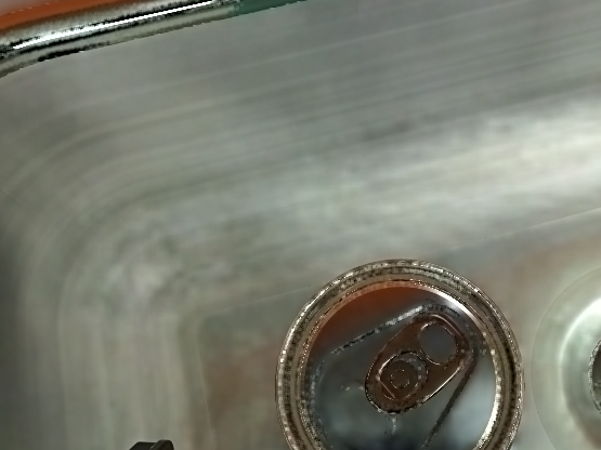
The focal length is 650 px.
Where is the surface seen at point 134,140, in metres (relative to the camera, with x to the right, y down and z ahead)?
(-0.051, -0.027, 0.219)

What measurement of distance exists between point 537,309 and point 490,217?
0.134ft

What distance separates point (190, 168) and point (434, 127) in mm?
90

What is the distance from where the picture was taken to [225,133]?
0.225 meters

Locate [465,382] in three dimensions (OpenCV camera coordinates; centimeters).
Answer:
(3.6, 3.4, 13.7)

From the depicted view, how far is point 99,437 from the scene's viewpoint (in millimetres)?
232

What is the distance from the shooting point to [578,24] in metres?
0.203

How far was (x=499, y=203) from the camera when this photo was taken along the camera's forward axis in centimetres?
25.1

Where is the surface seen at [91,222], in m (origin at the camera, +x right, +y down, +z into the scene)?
(-0.071, -0.001, 0.244)

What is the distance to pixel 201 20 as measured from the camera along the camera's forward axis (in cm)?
17.5

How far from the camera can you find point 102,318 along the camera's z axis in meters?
0.250

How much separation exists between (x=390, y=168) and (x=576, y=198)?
0.255 ft

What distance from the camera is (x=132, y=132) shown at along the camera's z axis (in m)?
0.215

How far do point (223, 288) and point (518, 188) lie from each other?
4.84 inches

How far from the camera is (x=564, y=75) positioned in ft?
0.749

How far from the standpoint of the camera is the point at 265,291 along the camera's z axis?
257 millimetres
